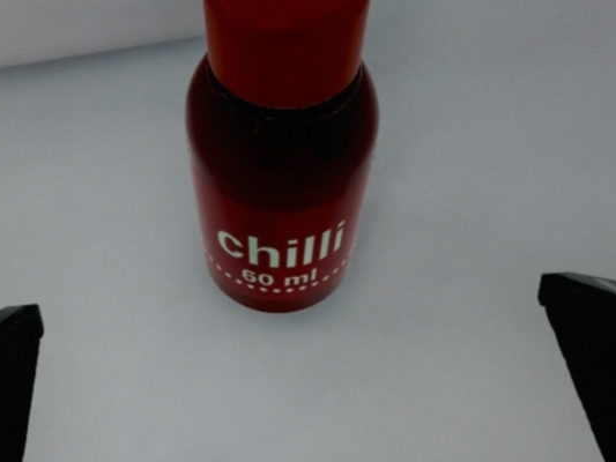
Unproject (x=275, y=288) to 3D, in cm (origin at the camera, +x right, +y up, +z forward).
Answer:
(-0.8, -1.5, 17.6)

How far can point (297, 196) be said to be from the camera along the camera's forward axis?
14.2 centimetres

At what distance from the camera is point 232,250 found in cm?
16.5

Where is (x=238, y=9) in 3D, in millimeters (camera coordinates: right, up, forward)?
(-12, 37, 113)

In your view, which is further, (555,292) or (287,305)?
(287,305)

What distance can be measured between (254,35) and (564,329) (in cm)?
6.8

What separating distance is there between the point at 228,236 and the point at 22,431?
7.5cm

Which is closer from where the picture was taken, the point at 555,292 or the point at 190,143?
the point at 555,292

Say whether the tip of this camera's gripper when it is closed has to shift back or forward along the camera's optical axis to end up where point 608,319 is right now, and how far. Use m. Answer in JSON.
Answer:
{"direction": "back", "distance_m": 0.018}

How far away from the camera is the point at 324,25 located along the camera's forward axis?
0.114 meters

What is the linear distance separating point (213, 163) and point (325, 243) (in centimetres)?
3.7

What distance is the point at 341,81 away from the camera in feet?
0.421

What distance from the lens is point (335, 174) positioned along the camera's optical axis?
0.141 m

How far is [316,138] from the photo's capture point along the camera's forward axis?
134 mm

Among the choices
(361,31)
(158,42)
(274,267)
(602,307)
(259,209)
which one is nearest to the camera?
(602,307)

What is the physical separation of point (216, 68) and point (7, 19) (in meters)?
0.125

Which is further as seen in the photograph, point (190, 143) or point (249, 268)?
point (249, 268)

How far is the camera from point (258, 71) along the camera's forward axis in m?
0.121

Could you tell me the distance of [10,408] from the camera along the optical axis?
0.294 feet

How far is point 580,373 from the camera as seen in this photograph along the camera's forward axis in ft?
0.335

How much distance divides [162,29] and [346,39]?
137mm

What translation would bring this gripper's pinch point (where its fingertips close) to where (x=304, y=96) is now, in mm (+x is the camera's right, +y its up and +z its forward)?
(1, 37, 15)

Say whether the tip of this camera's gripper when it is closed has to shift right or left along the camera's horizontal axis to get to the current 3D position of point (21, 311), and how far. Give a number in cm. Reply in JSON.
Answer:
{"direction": "left", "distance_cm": 4.1}

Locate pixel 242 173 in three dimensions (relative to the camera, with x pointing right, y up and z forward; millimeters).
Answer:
(-13, 12, 138)

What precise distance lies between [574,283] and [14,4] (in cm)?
19.0

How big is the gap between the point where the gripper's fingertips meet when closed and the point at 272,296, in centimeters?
7.0

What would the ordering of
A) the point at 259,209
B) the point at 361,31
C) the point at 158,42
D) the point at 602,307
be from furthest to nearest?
the point at 158,42
the point at 259,209
the point at 361,31
the point at 602,307
